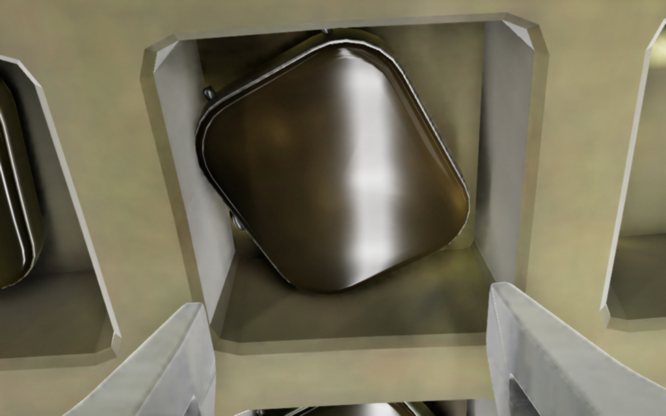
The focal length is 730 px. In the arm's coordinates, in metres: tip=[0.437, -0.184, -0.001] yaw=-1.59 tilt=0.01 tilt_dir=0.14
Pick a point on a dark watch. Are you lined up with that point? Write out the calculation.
Dark watch: pixel (367, 194)
Going straight down, the gripper lands at: (342, 231)
Error right in the picture ~ 0.005 m
Error up in the picture ~ 0.008 m
Picture right, in the arm's axes = (cos(yaw), sin(yaw)) = (cos(-1.59), sin(-1.59)) = (-0.019, -1.000)
Picture up, in the arm's axes = (-sin(yaw), cos(yaw)) = (1.000, -0.019)
Move = error right * picture right + error up * picture up = 0.005 * (-0.019, -1.000) + 0.008 * (1.000, -0.019) = (0.008, -0.005) m
Goal = tip + move = (0.437, -0.184) + (0.008, -0.005) = (0.445, -0.189) m
Length of the move = sqrt(0.008**2 + (-0.005)**2) = 0.009 m
Lined up (within 0.02 m)? 0.009 < 0.02, so yes
